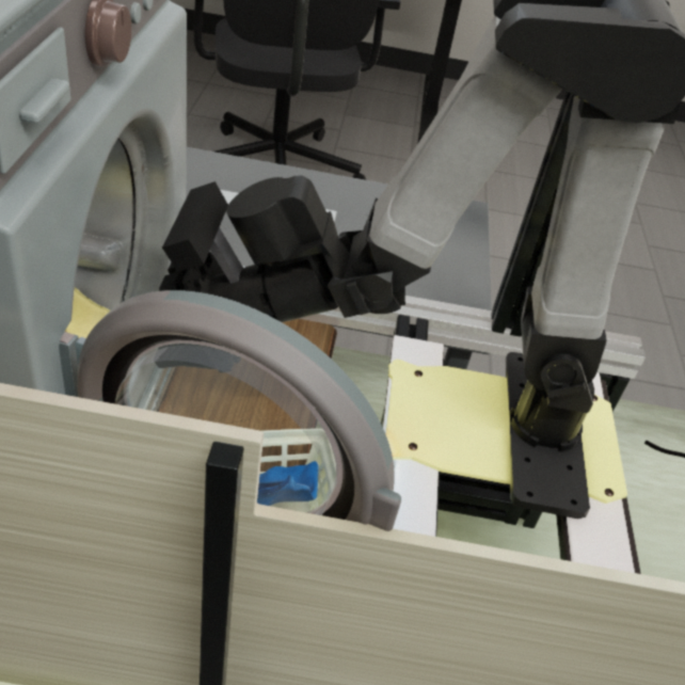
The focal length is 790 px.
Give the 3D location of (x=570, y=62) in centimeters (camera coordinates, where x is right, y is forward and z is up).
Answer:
(14.4, 49.5, 17.7)

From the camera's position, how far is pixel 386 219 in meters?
0.608

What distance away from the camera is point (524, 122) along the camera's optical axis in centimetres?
54.5

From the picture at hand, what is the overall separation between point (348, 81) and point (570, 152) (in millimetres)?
2093

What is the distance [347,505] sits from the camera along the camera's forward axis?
56.4 cm

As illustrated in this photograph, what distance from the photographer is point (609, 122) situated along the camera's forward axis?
53.0 cm

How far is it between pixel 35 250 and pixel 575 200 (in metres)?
0.377

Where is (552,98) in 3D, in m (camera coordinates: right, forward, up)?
(0.141, 0.527, 0.164)

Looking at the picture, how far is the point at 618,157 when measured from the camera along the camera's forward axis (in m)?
0.551

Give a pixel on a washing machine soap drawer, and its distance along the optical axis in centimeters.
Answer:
(12, 105), 44.4 centimeters

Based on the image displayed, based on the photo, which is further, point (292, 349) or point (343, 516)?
point (343, 516)

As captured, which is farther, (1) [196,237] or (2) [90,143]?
(1) [196,237]

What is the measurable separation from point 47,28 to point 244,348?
0.751 feet

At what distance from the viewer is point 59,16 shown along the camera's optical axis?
0.494 m

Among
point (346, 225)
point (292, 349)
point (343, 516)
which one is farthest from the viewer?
point (346, 225)

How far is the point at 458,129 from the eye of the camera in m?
0.557

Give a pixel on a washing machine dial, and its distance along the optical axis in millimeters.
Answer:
[111,18], 540 millimeters

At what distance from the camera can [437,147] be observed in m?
0.569

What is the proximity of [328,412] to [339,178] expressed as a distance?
43.64 inches
